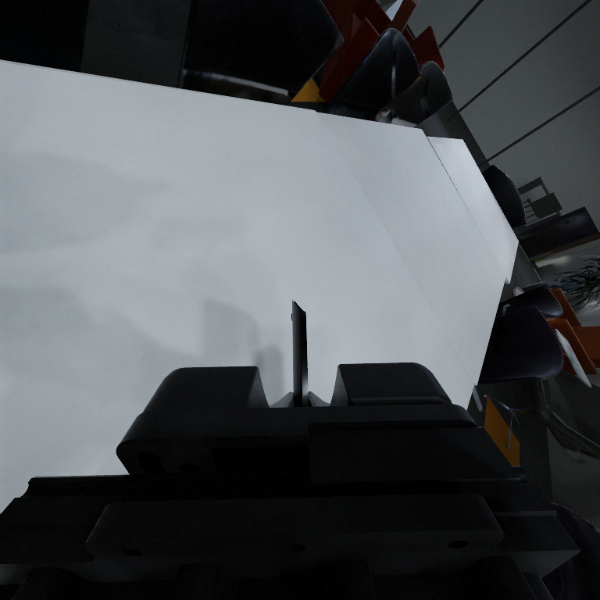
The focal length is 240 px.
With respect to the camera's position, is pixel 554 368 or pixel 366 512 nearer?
pixel 366 512

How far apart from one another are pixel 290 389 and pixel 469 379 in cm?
50.5

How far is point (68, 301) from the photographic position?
0.21 metres

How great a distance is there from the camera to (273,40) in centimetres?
64.3

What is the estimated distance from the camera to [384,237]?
21.89 inches

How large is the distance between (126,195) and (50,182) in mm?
59

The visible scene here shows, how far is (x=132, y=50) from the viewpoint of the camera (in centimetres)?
118.2

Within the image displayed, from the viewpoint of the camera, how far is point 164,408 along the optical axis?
43 millimetres

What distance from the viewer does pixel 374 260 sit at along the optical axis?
50.1 cm

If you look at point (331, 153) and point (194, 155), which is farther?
point (331, 153)

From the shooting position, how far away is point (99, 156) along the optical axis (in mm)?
261

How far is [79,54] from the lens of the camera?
0.42m

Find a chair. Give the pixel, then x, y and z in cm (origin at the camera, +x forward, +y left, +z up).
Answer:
(363, 96), at (121.7, -32.6, 104.2)

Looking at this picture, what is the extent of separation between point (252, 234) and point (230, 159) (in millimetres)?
129

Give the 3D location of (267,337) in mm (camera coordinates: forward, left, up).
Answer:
(305, 42, -49)

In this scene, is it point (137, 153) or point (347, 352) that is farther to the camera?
point (347, 352)

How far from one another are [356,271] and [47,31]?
0.64 meters

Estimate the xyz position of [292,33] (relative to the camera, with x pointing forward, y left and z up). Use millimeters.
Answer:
(647, 20, 726)
